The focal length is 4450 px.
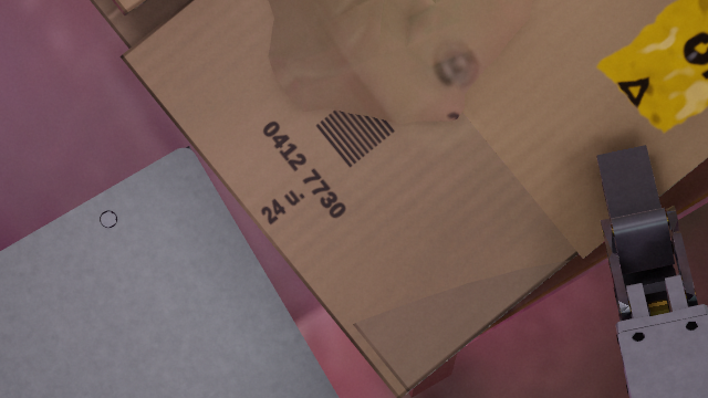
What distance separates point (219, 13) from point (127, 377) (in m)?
0.466

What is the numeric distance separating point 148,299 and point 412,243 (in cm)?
46.6

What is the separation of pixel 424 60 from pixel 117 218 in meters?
0.487

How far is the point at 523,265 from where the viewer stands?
2017 millimetres

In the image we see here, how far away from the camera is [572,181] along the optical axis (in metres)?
2.019

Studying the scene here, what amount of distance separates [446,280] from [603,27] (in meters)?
0.135

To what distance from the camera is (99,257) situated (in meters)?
2.467

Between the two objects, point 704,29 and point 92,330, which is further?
point 92,330

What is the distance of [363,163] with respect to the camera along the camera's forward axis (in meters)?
2.025

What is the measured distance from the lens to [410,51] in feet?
6.610

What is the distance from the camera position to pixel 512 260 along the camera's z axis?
6.619ft

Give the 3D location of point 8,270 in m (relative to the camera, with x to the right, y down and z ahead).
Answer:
(-0.192, 0.040, 2.466)

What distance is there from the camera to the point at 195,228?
2.470 metres

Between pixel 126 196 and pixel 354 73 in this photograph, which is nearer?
pixel 354 73

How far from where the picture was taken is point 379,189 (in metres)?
2.024

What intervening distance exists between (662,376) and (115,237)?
0.657 m

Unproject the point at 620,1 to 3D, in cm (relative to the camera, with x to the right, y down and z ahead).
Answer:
(12.1, -9.0, 202.5)

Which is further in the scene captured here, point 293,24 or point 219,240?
point 219,240

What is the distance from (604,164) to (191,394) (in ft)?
1.699

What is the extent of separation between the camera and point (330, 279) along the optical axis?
2.022 m

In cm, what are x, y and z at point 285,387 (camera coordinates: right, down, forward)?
(-3.8, 10.4, 245.8)
